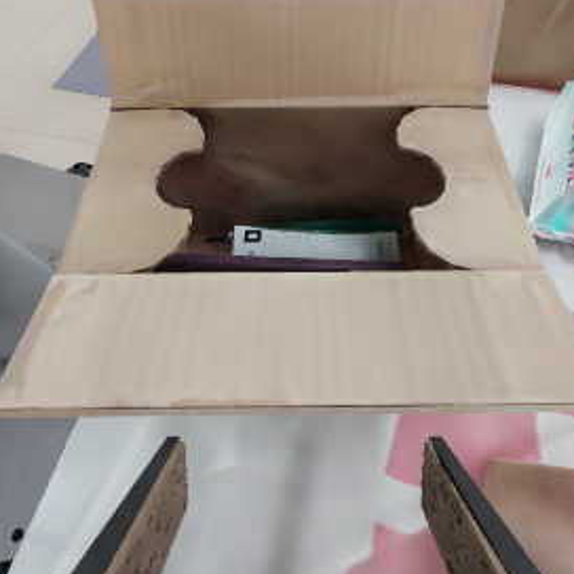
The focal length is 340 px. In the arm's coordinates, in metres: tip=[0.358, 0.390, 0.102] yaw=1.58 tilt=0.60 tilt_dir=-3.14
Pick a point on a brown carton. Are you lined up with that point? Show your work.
Brown carton: pixel (212, 112)
Going straight down, the gripper lands at: (302, 453)
Offset right in the picture ~ -0.051 m
Offset up in the picture ~ 0.174 m
Picture right, in the arm's axes = (cos(yaw), sin(yaw)) = (cos(1.58), sin(1.58)) = (-0.009, 1.000)
Picture up, in the arm's axes = (-sin(yaw), cos(yaw)) = (-1.000, -0.009)
Move = offset right * picture right + offset up * picture up = -0.051 * (-0.009, 1.000) + 0.174 * (-1.000, -0.009) = (-0.174, -0.053) m
Goal = tip + move = (0.358, 0.390) + (-0.174, -0.053) = (0.184, 0.337) m
Length of the move = sqrt((-0.174)**2 + (-0.053)**2) = 0.182 m
Lined up (within 0.02 m)? 0.182 >= 0.02, so no
